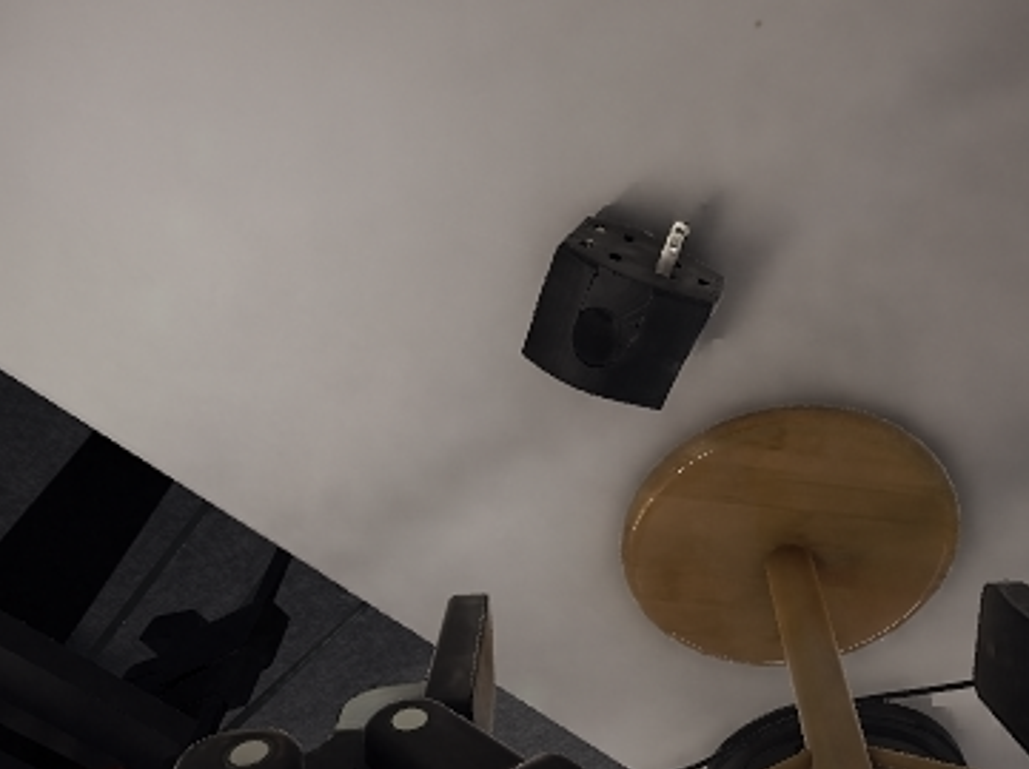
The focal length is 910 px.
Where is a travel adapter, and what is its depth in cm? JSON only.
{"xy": [631, 300], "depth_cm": 32.6}
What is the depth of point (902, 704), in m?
0.529
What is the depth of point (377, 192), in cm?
36.0
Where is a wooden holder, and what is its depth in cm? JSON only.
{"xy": [808, 579], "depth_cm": 42.2}
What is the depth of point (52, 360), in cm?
41.1
